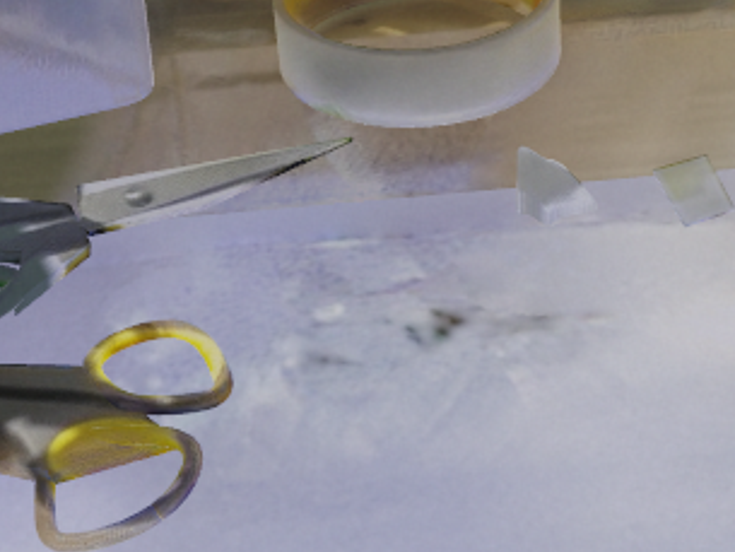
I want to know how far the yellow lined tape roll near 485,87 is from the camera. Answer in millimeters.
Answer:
587 millimetres from the camera.
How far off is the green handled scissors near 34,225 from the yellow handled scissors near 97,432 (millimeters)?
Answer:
Looks like 88 millimetres.
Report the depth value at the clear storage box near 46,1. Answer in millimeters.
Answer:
That's 577 millimetres.
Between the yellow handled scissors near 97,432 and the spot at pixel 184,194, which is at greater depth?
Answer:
Farther: the spot at pixel 184,194
